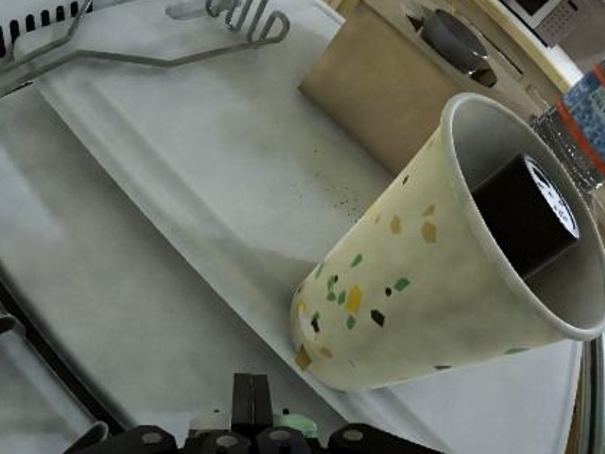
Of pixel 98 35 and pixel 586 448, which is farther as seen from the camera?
pixel 586 448

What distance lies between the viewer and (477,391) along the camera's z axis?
8.79 inches

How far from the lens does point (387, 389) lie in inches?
7.63

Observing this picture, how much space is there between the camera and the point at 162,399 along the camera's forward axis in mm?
178

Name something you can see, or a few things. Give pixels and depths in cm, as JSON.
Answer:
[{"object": "patterned paper coffee cup", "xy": [384, 278], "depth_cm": 12.5}, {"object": "microwave", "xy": [549, 23], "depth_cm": 125.9}]

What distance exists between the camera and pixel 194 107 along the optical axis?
219mm

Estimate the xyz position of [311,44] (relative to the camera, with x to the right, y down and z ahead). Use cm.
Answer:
(1.0, -14.4, 31.5)

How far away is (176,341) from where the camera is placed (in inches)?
7.70

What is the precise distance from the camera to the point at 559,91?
1257mm

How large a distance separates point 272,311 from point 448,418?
0.115 m

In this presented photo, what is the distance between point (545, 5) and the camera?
3.994ft

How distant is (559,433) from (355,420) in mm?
188

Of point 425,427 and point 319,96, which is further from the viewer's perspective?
point 319,96

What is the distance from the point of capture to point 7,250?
6.68 inches

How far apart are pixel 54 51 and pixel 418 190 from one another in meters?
0.201

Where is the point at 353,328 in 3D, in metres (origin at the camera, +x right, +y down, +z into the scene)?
(0.018, 0.035, 0.145)

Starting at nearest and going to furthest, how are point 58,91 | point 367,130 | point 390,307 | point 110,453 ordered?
point 110,453
point 390,307
point 58,91
point 367,130

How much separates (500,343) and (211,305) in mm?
148
